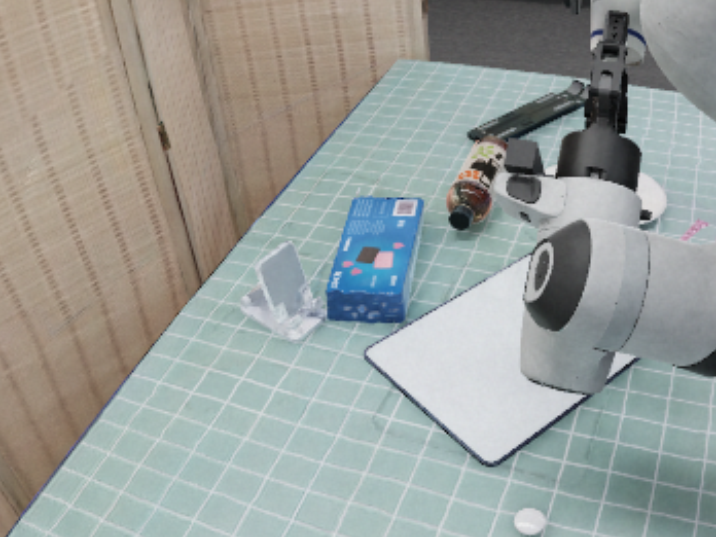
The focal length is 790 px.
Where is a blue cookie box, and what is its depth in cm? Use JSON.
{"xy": [359, 293], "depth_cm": 91.2}
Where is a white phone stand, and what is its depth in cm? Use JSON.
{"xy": [274, 309], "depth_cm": 90.7}
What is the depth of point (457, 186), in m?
1.05
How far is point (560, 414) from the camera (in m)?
0.81
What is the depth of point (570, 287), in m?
0.55
